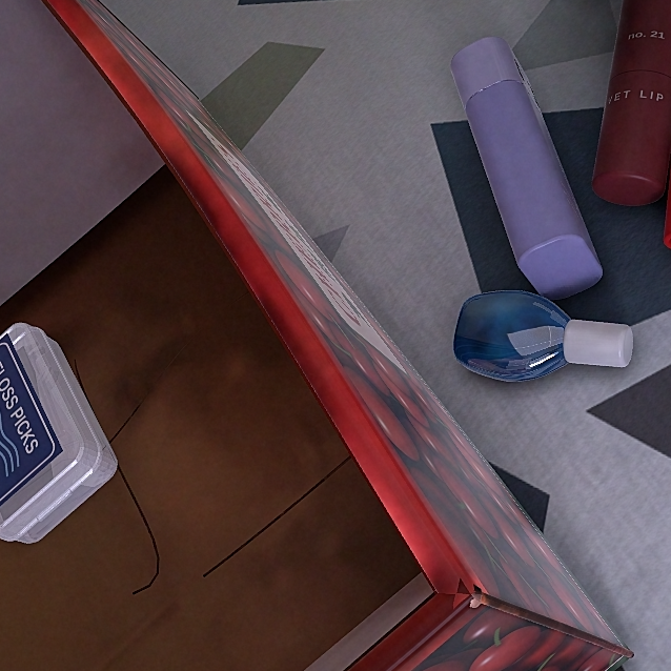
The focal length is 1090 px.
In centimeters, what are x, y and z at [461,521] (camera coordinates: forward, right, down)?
(23.0, 2.6, 3.9)

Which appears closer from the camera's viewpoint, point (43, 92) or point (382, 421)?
point (382, 421)

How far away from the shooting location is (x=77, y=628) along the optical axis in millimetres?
384

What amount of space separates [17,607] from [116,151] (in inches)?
6.90

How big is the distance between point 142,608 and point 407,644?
19.5 cm

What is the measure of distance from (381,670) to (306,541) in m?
0.156

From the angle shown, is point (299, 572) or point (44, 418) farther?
point (44, 418)

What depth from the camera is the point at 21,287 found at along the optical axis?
44.7 cm

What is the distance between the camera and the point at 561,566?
0.997 feet

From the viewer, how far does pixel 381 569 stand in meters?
0.341

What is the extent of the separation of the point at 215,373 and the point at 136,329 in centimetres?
4.6

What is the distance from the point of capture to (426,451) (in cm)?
25.1

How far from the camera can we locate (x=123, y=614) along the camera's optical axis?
377mm

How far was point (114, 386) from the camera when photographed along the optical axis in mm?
421

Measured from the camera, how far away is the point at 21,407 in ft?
1.332

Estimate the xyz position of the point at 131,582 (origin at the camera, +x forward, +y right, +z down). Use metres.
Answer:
(0.381, -0.070, 0.085)
